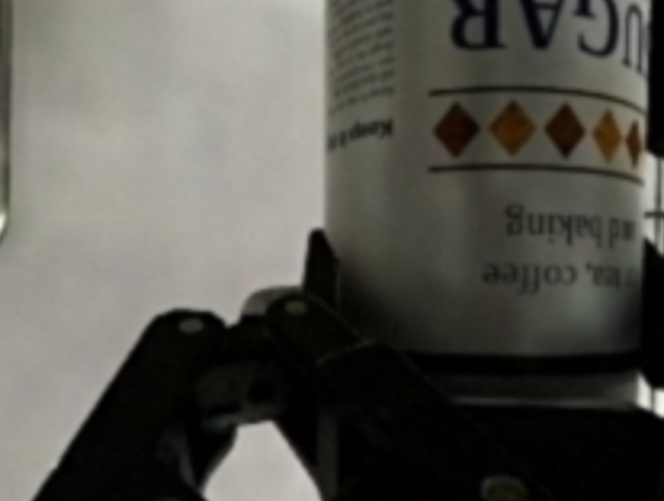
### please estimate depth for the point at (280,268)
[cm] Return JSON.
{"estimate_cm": 32.2}

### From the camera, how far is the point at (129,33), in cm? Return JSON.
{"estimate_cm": 27.1}

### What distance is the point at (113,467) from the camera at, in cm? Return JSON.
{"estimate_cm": 8.2}

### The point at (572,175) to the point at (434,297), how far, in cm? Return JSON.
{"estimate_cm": 3.6}

